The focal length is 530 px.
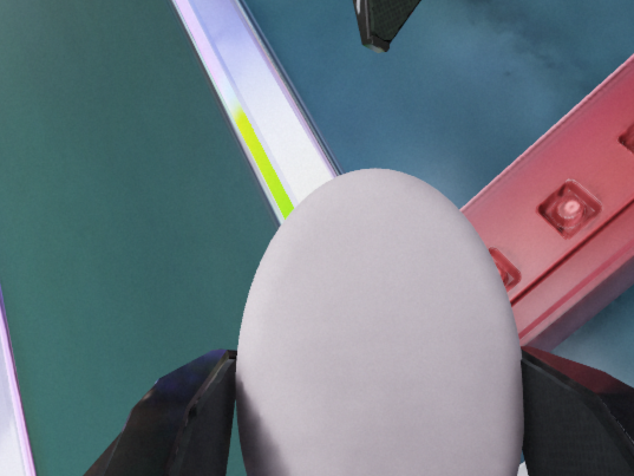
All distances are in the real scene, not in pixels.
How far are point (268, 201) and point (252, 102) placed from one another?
0.240 feet

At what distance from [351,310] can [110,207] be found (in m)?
0.345

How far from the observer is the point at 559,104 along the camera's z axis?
0.272 meters

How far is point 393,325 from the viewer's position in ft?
0.293

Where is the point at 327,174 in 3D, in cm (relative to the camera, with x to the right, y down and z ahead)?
(0.7, -3.7, 32.0)

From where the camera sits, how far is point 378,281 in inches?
3.61

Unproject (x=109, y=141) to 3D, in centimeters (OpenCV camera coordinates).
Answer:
(-15.7, -7.2, 41.8)

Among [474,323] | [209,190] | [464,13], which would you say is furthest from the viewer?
[209,190]

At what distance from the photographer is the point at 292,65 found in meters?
0.357

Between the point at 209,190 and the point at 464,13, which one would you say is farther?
the point at 209,190

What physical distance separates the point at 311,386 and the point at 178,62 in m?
0.371

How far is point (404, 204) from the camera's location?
9.6 centimetres

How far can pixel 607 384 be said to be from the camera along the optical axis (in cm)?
7.1

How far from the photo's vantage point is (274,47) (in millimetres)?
369

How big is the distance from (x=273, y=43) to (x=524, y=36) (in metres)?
0.162

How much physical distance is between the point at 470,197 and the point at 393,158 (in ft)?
0.167

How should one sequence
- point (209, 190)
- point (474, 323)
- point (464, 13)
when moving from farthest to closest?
point (209, 190) > point (464, 13) > point (474, 323)

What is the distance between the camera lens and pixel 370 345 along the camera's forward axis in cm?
8.8

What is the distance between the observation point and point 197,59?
1.317 feet

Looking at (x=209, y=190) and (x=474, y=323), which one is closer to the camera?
(x=474, y=323)

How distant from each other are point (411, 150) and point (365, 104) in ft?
0.147

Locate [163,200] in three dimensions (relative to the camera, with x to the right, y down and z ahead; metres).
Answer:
(-0.105, -0.025, 0.375)
